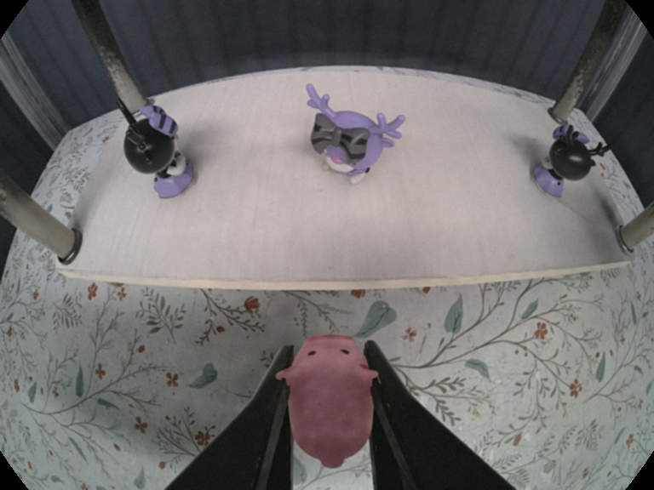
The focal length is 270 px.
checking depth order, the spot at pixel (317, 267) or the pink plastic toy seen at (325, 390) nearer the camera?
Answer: pink plastic toy seen at (325, 390)
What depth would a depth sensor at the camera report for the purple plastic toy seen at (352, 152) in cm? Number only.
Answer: 11.5
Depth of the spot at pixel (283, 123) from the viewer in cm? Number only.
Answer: 17.4
